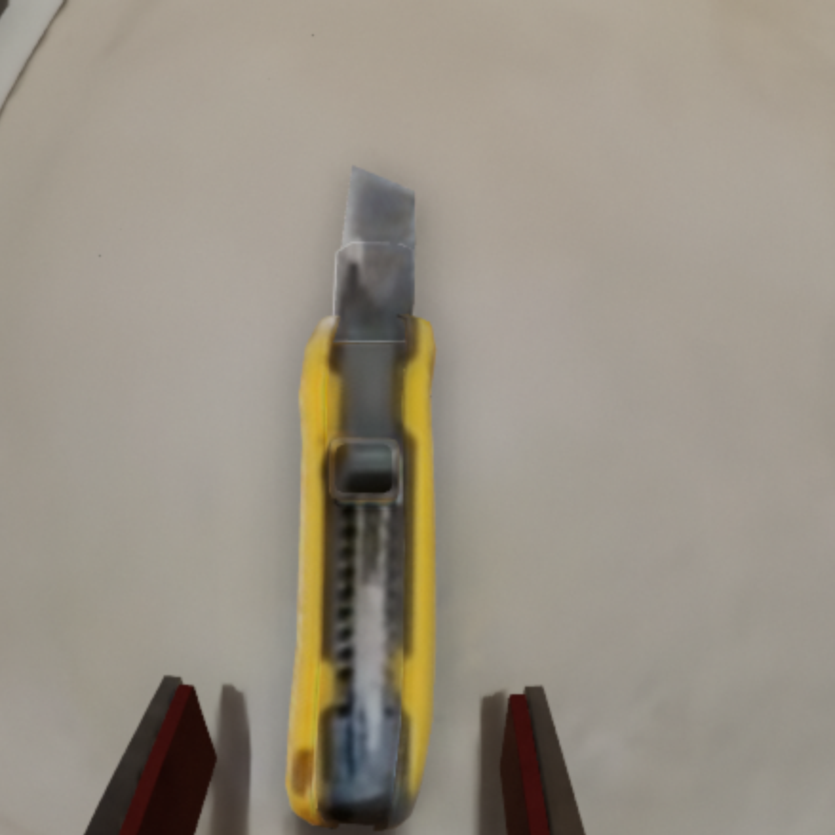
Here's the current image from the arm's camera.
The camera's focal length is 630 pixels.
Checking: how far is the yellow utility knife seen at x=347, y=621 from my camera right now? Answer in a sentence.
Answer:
From the viewpoint of this photo, the yellow utility knife seen at x=347, y=621 is 149mm away.
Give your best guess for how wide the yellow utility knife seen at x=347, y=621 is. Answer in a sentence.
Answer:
The yellow utility knife seen at x=347, y=621 is roughly 32mm across.
